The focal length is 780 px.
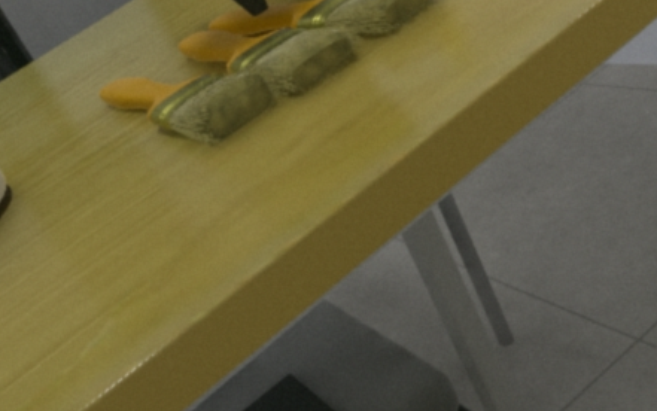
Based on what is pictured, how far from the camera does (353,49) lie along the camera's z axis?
1.064ft

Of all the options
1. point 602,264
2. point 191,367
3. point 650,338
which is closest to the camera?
point 191,367

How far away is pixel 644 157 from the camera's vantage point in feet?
4.94

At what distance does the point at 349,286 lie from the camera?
5.084 ft

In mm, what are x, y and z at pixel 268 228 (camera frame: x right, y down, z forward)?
(-18, 7, 233)

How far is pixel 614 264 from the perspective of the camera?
51.03 inches

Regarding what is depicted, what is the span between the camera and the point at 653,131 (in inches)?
61.53

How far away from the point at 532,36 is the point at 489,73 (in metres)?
0.02

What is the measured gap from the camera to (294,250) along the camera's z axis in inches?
8.64

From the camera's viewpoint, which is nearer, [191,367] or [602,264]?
[191,367]

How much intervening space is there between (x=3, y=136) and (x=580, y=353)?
91.6 centimetres

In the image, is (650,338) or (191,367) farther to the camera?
(650,338)

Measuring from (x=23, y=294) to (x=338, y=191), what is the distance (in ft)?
0.41

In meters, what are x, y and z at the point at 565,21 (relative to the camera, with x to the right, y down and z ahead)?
(0.078, -0.061, 0.267)

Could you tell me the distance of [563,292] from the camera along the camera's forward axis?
4.227 feet

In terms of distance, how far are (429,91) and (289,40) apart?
0.10 m

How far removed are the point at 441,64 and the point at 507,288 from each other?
1119mm

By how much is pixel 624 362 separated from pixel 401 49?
3.070 feet

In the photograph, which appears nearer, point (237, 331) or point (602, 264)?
point (237, 331)

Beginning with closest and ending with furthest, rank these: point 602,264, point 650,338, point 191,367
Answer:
point 191,367, point 650,338, point 602,264

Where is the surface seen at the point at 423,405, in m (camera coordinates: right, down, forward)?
(0.112, 0.238, 0.943)

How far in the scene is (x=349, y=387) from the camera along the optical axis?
991 millimetres

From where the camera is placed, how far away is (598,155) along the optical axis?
5.160 ft
